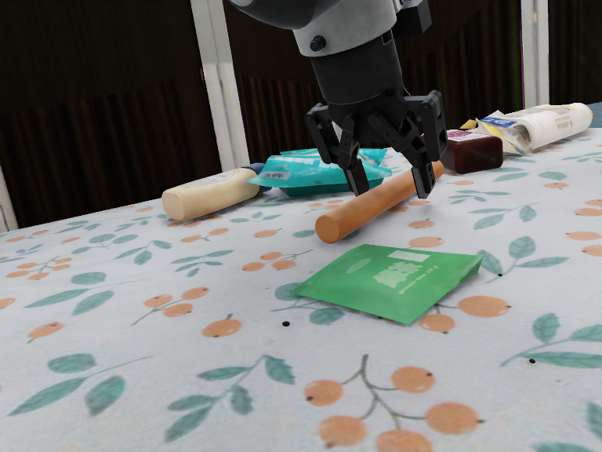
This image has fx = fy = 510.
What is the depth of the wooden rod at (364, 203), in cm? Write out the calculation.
Real size ≈ 2.5 cm
Edge pixels: (360, 195), (372, 218)
Size in the image = √((372 - 360)² + (218 - 195)²) = 26 px
Depth = focal length · real size / size in the image = 510 · 2.5 / 26 = 49.0 cm
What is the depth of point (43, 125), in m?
1.00
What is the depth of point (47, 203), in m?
1.04
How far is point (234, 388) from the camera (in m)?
0.26
